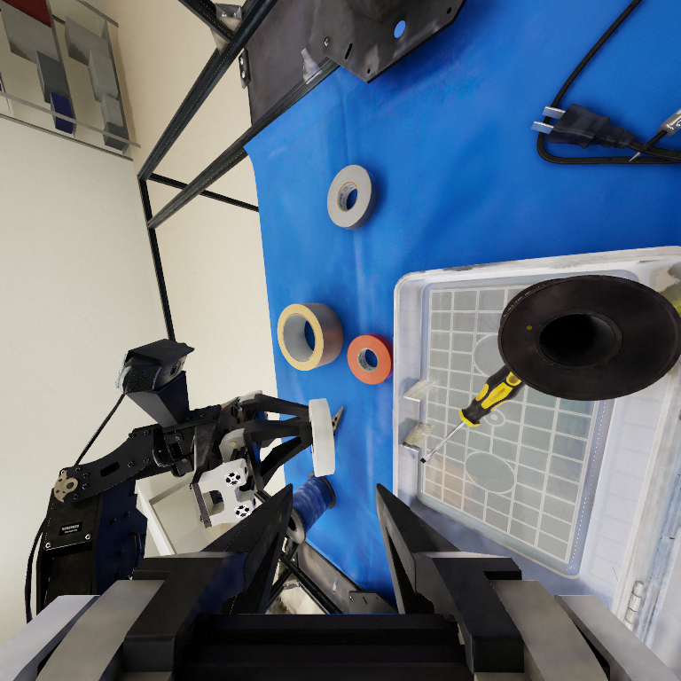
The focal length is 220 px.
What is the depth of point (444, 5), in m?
0.190
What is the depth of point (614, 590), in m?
0.163
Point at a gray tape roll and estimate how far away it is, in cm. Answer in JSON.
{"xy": [362, 176], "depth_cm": 28.0}
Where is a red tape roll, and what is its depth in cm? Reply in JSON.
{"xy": [387, 362], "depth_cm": 30.5}
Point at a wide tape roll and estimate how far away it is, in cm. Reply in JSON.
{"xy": [316, 316], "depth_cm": 33.2}
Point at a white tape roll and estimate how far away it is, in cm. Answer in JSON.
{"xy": [324, 434], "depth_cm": 20.0}
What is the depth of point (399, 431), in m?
0.251
